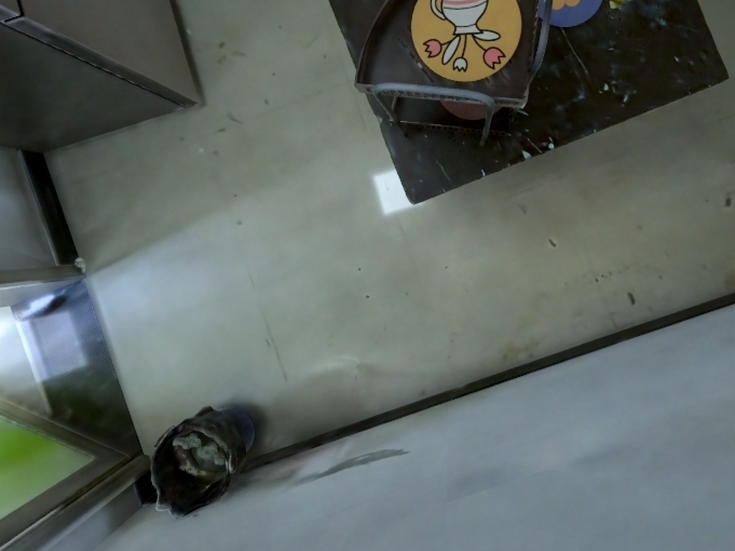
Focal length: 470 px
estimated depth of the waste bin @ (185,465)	1.76 m
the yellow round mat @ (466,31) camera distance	0.64 m
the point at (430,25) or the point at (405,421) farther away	the point at (405,421)
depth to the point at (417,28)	0.65 m
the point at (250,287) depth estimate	1.83 m
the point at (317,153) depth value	1.74 m
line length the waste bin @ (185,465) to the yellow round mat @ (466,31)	1.67 m
